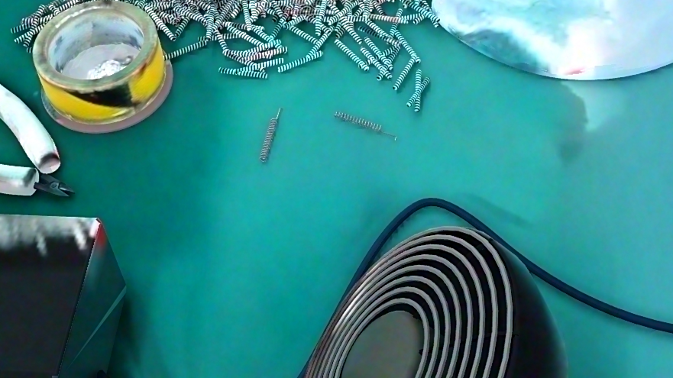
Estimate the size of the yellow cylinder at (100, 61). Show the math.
True size: about 11.1 cm
Edge pixels: (86, 2), (118, 130)
Apparent size = sqrt((118 - 86)^2 + (130 - 2)^2) = 132 px
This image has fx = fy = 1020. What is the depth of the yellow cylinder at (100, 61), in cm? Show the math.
Depth = focal length * true size / apparent size = 1020 * 11.1 / 132 = 85.8 cm
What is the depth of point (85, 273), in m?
0.618
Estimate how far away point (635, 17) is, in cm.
86.1
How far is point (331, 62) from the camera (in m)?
0.853
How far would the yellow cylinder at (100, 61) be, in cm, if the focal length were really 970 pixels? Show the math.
Depth = focal length * true size / apparent size = 970 * 11.1 / 132 = 81.6 cm
